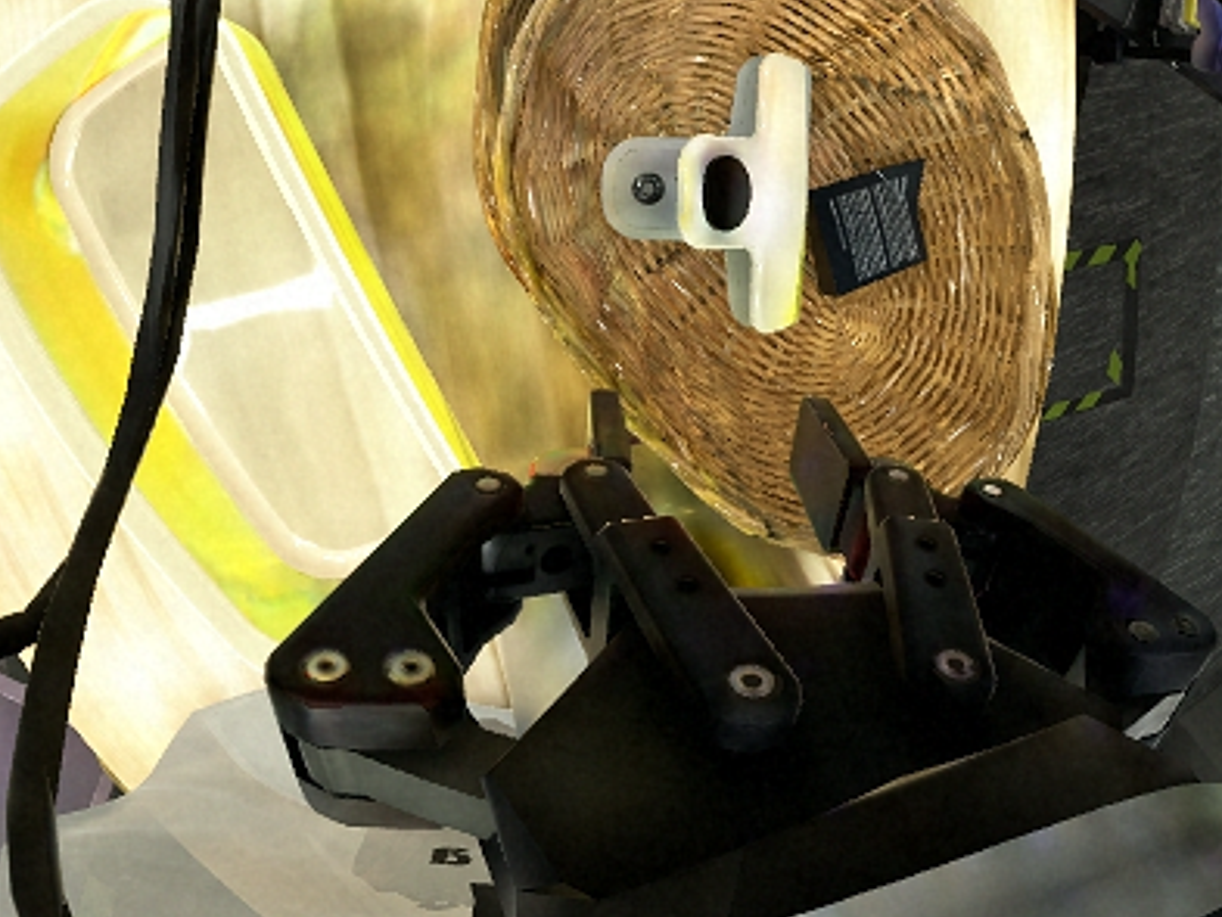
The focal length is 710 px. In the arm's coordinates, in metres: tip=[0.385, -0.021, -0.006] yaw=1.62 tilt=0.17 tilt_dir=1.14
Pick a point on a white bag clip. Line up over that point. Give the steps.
White bag clip: pixel (757, 200)
Going straight down, the gripper lands at: (647, 330)
Gap right in the image ≈ 0.024 m
Gap up in the image ≈ 0.048 m
Image right, in the arm's axes = (cos(yaw), sin(yaw)) = (cos(1.62), sin(1.62)) = (-0.049, 0.999)
Image up, in the arm's axes = (-sin(yaw), cos(yaw)) = (-0.999, -0.049)
Move = gap right × image right + gap up × image up = 0.024 × (-0.049, 0.999) + 0.048 × (-0.999, -0.049) = (-0.049, 0.022) m
Target = tip + move = (0.385, -0.021) + (-0.049, 0.022) = (0.336, 0.001) m
Length of the move = √((-0.049)² + 0.022²) = 0.054 m
Already lined up (within 0.02 m)? 0.054 ≥ 0.02, so no
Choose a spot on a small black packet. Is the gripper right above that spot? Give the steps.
Small black packet: pixel (875, 240)
Going straight down, the gripper lands at: (647, 330)
Gap right in the image ≈ 0.084 m
Gap up in the image ≈ 0.030 m
Image right, in the arm's axes = (cos(yaw), sin(yaw)) = (cos(1.62), sin(1.62)) = (-0.049, 0.999)
Image up, in the arm's axes = (-sin(yaw), cos(yaw)) = (-0.999, -0.049)
Move = gap right × image right + gap up × image up = 0.084 × (-0.049, 0.999) + 0.030 × (-0.999, -0.049) = (-0.034, 0.082) m
Target = tip + move = (0.385, -0.021) + (-0.034, 0.082) = (0.351, 0.061) m
Length of the move = √((-0.034)² + 0.082²) = 0.089 m
Lined up (within 0.02 m)? 0.089 ≥ 0.02, so no
